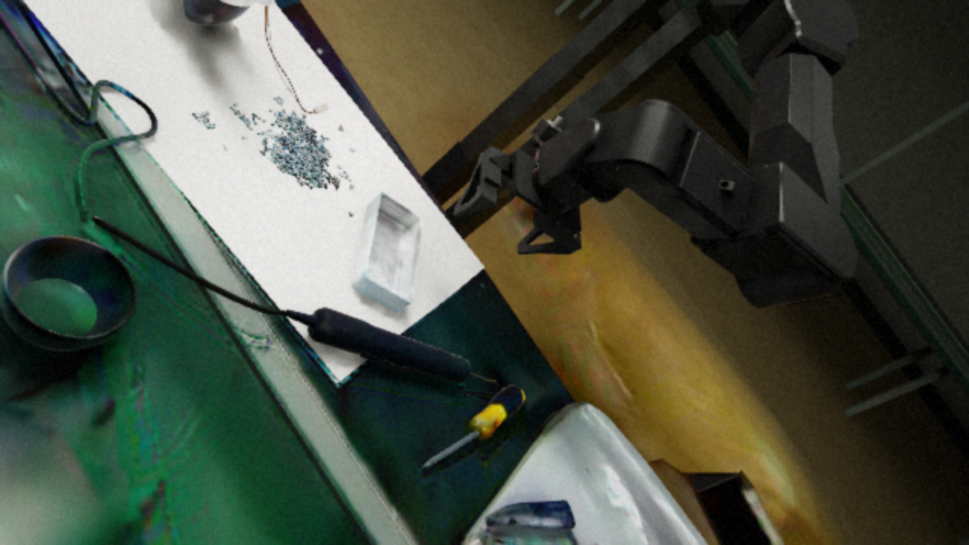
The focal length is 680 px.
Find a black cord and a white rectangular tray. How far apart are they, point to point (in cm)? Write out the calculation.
Black cord: at (233, 298), depth ≈ 60.1 cm
White rectangular tray: at (398, 233), depth ≈ 84.1 cm
Offset across the image ≈ 13.6 cm
Depth offset = 84.1 - 60.1 = 24.0 cm
Distance = √(offset across the image² + depth offset²) = √(13.6² + 24.0²) = 27.6 cm
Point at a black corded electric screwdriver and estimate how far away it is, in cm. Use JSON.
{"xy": [348, 329], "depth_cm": 65.4}
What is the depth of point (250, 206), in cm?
69.5
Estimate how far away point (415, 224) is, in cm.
84.9
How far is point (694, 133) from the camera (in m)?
0.66
